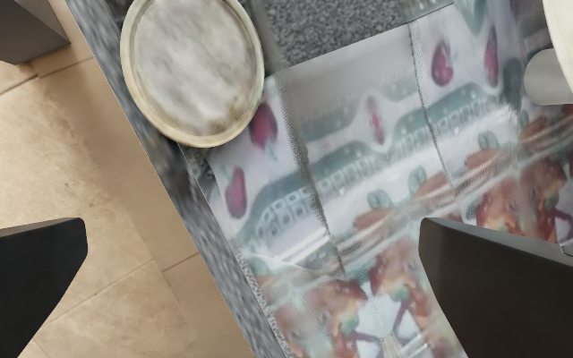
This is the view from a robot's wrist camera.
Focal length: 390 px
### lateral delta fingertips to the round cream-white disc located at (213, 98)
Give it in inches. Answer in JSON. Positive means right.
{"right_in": -1.5}

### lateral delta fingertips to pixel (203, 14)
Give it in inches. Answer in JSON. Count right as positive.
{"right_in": -1.7}

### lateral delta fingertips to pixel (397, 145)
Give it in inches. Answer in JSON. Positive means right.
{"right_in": 3.9}

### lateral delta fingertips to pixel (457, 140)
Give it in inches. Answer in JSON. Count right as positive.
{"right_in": 6.2}

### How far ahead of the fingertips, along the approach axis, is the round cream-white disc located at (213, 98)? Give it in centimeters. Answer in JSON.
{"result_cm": 15.7}

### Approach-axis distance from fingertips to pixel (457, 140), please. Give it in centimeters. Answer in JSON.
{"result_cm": 23.9}

